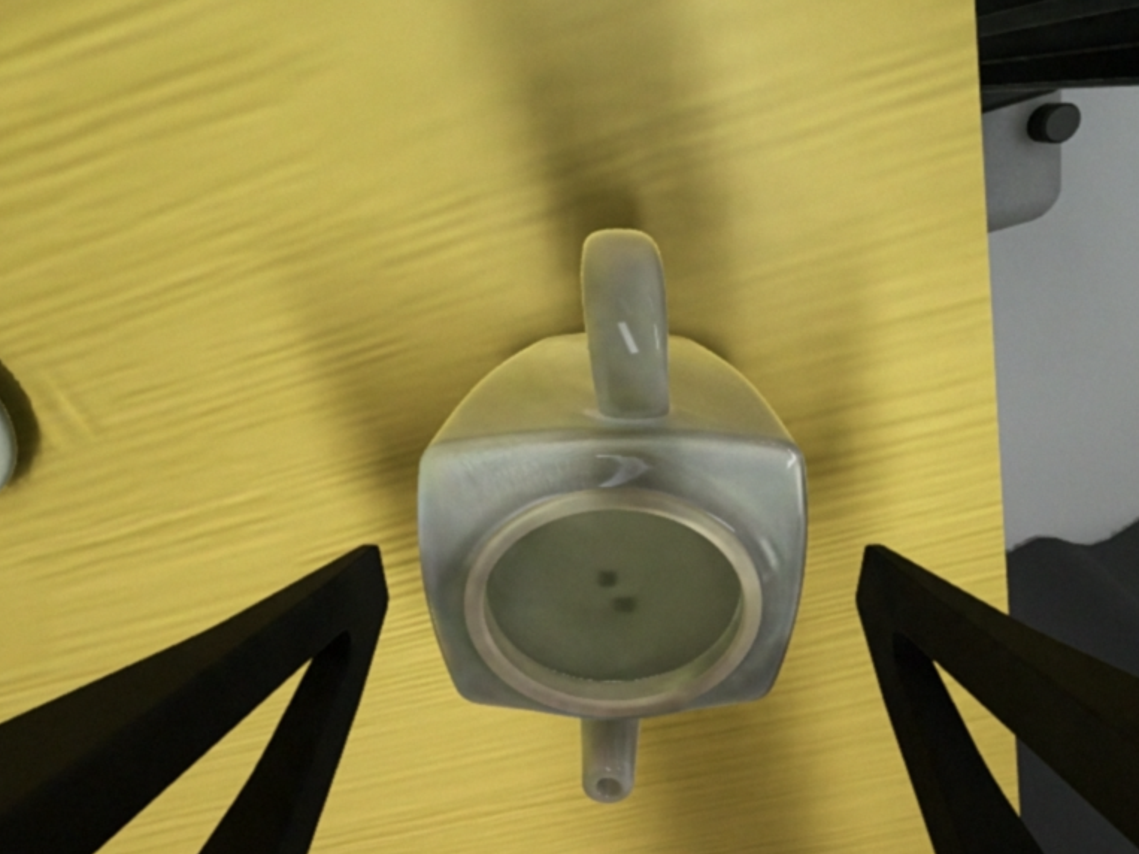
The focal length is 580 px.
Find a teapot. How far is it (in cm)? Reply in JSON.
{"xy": [615, 529], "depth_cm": 15.0}
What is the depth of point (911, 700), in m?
0.091
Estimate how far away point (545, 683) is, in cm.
10.3
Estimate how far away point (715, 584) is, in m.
0.133
